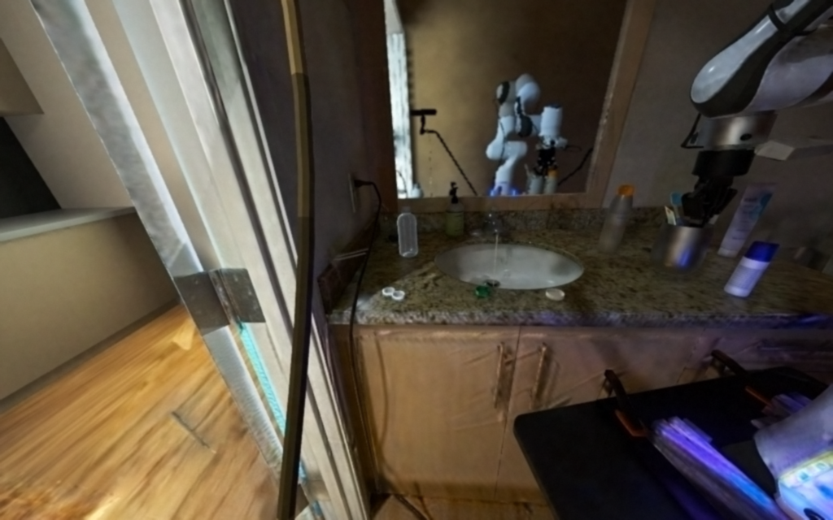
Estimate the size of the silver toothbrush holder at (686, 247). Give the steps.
Actual size ≈ 12.6 cm
Opposite edges: (671, 273), (688, 222)
Size in pixels = √((688 − 671)² + (273 − 222)²) = 54 px
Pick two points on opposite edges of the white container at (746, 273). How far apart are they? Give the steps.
Actual size ≈ 8.0 cm
Opposite edges: (733, 294), (755, 260)
Size in pixels = √((755 − 733)² + (294 − 260)²) = 40 px
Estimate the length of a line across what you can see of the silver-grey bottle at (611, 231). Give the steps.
Actual size ≈ 17.0 cm
Opposite edges: (605, 252), (624, 195)
Size in pixels = √((624 − 605)² + (252 − 195)²) = 60 px
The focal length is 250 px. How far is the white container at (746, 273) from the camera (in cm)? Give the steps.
Distance from the camera = focal length × actual size ÷ size in pixels = 250 × 8.0 ÷ 40 = 50.0 cm
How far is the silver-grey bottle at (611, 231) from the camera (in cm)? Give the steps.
Distance from the camera = focal length × actual size ÷ size in pixels = 250 × 17.0 ÷ 60 = 70.8 cm
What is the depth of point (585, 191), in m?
0.934
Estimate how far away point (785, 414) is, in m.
0.378
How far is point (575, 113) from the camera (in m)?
0.835
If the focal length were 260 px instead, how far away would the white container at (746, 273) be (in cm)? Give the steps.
Distance from the camera = focal length × actual size ÷ size in pixels = 260 × 8.0 ÷ 40 = 52.0 cm
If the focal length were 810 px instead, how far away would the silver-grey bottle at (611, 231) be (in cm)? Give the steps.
Distance from the camera = focal length × actual size ÷ size in pixels = 810 × 17.0 ÷ 60 = 229.5 cm
